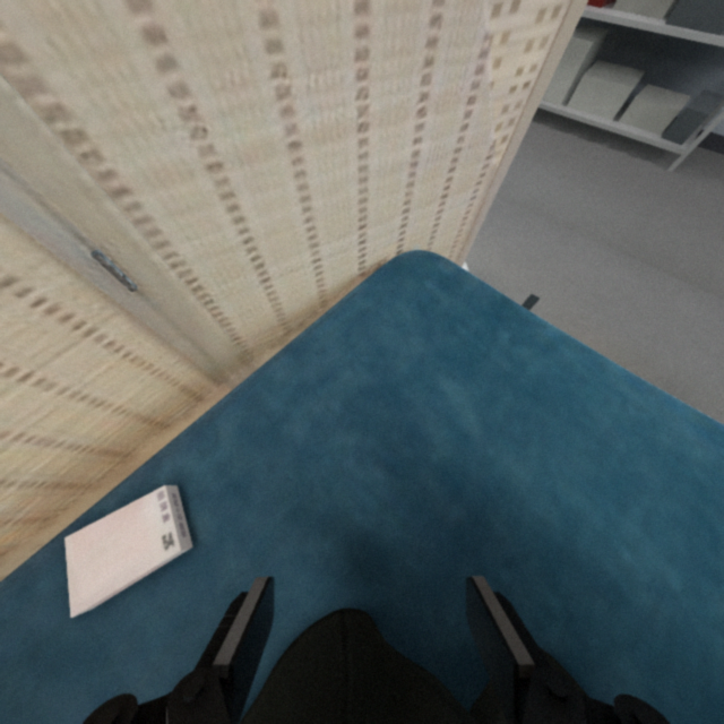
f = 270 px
Q: What is the true 3D distance from pixel (332, 216) to pixel (169, 63), in centimeters? Round it. Answer in JSON.
A: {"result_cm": 16}
Q: So is pixel (149, 312) further from the camera than 50 centimeters, would you say? Answer in JSON.
A: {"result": false}
Q: What's the length of the vector from pixel (98, 197) to pixel (84, 356), in centimeters? Round it. Answer in JSON.
A: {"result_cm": 16}
Q: What's the as-the-crow-flies distance from pixel (11, 516) to pixel (149, 312), in centimeters? Round it. Answer in JSON.
A: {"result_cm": 35}
